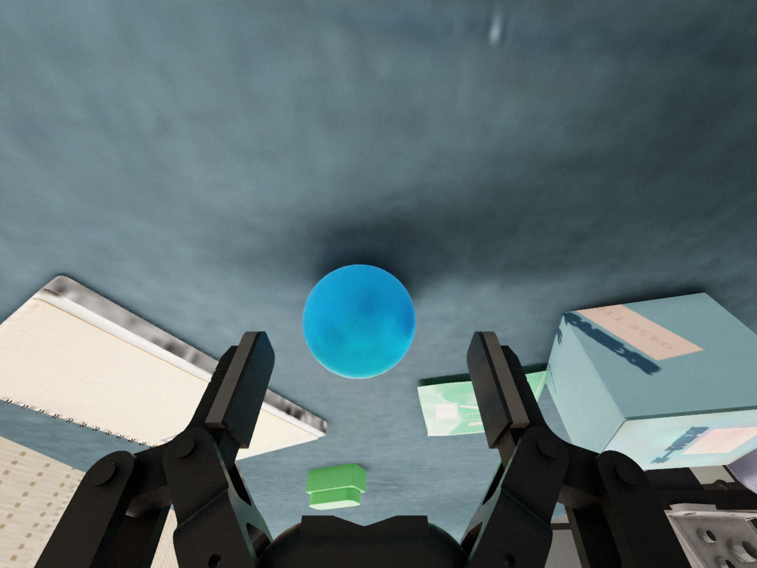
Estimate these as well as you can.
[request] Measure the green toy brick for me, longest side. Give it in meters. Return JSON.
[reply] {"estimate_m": 0.071}
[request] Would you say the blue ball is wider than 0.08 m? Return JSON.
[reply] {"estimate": false}
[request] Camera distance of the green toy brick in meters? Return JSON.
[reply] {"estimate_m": 0.332}
